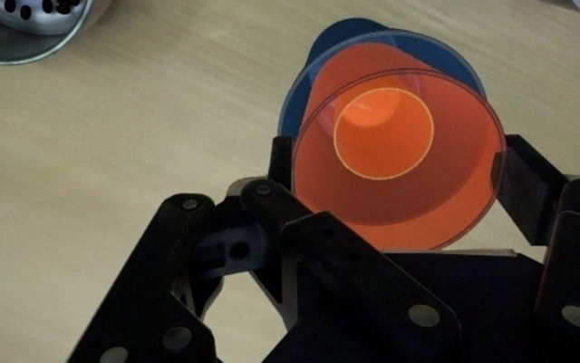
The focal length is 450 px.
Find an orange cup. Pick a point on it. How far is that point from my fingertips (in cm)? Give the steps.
Where the fingertips would meet: at (389, 149), depth ≈ 16.9 cm
Orange cup: at (376, 122), depth ≈ 23.2 cm
Forward = object depth − fingertip depth = 23.2 − 16.9 = 6.3 cm
Right of the fingertips ≈ 0.7 cm
Down from the fingertips ≈ -1.9 cm
Total distance = √(forward² + right² + down²) = √(6.3² + 0.7² + (-1.9)²) = 6.6 cm
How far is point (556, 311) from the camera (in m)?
0.073
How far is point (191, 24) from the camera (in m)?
0.281
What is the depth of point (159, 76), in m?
0.297
